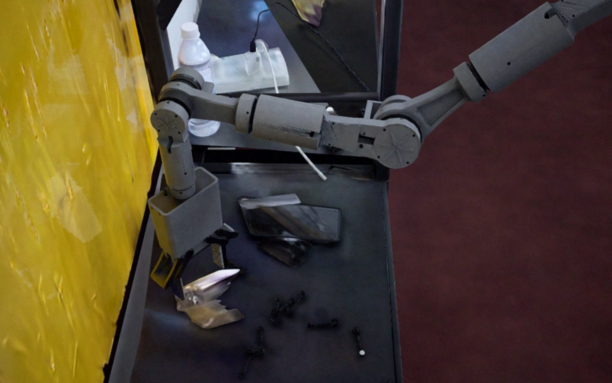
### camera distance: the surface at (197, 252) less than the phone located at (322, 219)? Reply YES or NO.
YES.

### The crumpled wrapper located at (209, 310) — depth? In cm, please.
115.3cm.

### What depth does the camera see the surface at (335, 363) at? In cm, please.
109.4cm.

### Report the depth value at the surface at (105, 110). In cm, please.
110.6cm.

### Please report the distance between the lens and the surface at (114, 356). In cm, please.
117.9cm.

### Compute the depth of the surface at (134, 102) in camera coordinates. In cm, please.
127.0cm.

